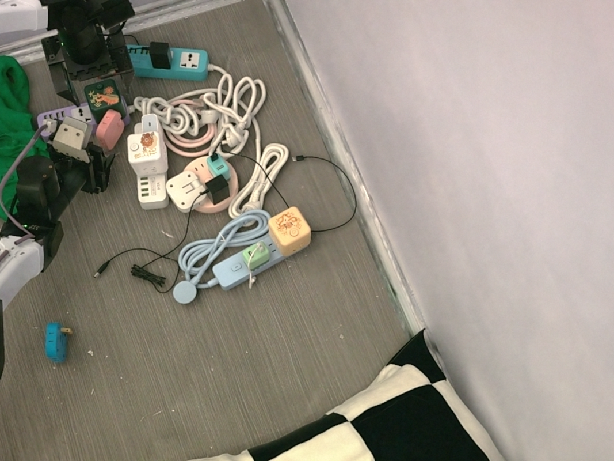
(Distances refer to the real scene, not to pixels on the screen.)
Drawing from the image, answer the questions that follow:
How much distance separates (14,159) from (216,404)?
574mm

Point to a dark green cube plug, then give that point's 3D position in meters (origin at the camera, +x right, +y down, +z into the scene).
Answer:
(96, 91), at (-0.371, -0.244, 1.539)

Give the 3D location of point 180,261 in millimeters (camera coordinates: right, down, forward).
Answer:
(-219, 54, 1510)

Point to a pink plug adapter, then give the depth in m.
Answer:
(105, 131), 1.517 m

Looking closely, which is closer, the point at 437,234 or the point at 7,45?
the point at 437,234

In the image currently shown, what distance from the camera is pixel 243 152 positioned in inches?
63.00

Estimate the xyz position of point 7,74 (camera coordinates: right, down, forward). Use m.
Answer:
(-0.568, -0.295, 1.654)

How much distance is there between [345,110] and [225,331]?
1.471 feet

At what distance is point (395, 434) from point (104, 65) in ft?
2.514

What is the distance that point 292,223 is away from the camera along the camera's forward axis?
57.29 inches

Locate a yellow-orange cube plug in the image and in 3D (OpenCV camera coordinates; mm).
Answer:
(285, 234), at (-36, 7, 1448)

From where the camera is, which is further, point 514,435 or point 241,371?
point 241,371

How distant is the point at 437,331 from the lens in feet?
4.773

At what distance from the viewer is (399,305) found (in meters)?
1.518

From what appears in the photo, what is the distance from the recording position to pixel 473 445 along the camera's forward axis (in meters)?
1.235

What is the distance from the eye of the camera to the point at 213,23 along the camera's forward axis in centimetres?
170.2

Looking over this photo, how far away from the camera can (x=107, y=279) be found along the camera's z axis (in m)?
1.507

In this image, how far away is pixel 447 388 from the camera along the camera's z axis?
4.343 ft

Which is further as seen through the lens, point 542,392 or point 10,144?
point 10,144

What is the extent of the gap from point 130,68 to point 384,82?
46.1 cm
